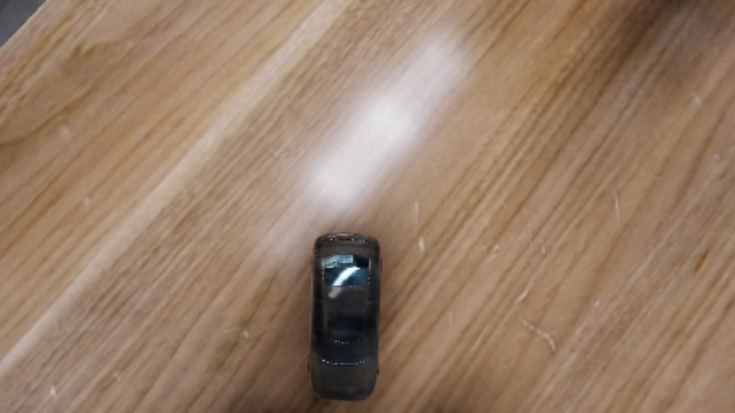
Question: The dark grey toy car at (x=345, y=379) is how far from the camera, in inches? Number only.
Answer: 5.3

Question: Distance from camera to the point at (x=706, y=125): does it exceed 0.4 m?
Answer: no

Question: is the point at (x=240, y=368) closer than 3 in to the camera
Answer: no

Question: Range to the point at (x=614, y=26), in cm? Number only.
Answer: 17.1

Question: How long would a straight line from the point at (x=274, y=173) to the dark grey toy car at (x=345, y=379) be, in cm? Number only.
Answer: 9.8

